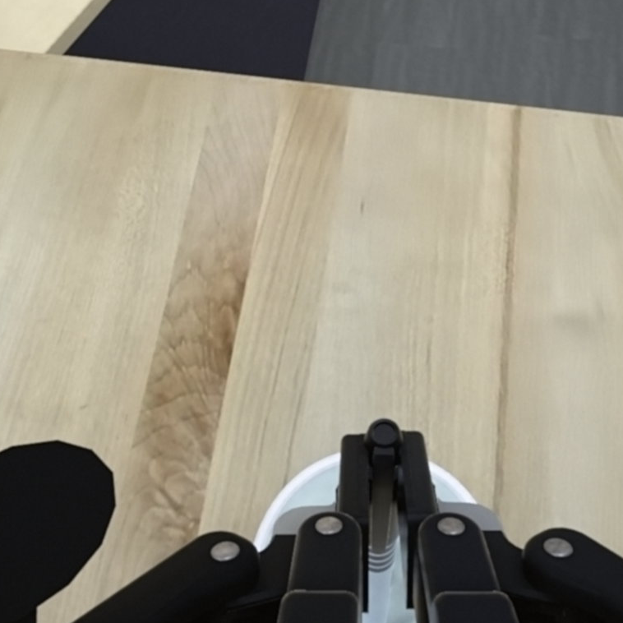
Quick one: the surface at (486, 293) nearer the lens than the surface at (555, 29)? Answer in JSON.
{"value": true}
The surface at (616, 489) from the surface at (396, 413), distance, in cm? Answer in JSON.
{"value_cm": 11.5}
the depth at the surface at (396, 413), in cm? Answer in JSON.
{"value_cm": 37.7}
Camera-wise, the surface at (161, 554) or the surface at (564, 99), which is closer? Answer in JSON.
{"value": "surface at (161, 554)"}
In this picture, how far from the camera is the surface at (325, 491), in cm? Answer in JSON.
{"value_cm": 30.1}
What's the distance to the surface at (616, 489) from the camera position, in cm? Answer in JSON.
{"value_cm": 35.8}
